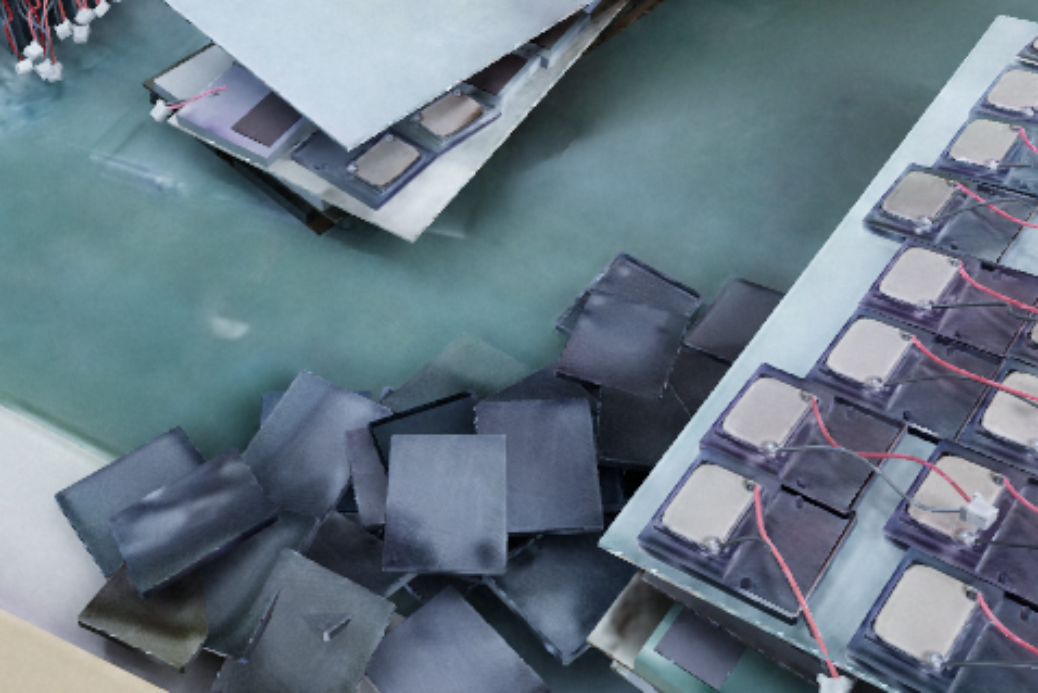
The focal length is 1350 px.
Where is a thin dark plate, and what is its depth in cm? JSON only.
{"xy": [161, 539], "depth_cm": 28.2}
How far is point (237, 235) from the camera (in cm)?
35.7
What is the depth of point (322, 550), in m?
0.284
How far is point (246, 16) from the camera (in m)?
0.366
